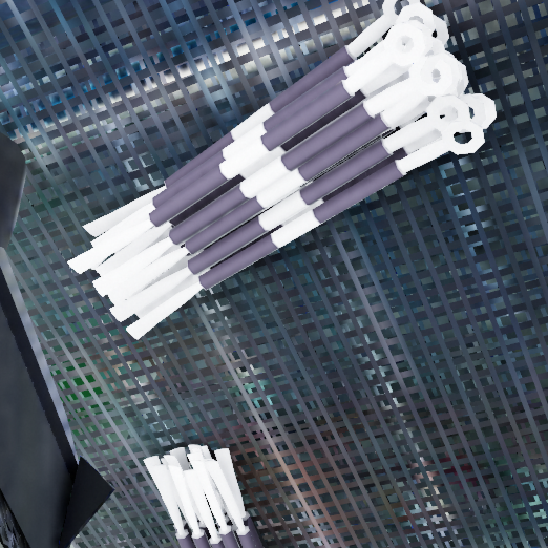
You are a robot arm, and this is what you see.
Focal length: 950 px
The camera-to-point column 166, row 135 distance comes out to 9.3 inches.
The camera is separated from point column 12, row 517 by 4.5 inches.
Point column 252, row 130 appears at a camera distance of 8.5 inches.
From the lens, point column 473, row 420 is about 10.4 inches away.
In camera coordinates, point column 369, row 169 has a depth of 8.4 inches.
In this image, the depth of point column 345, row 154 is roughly 8.2 inches.
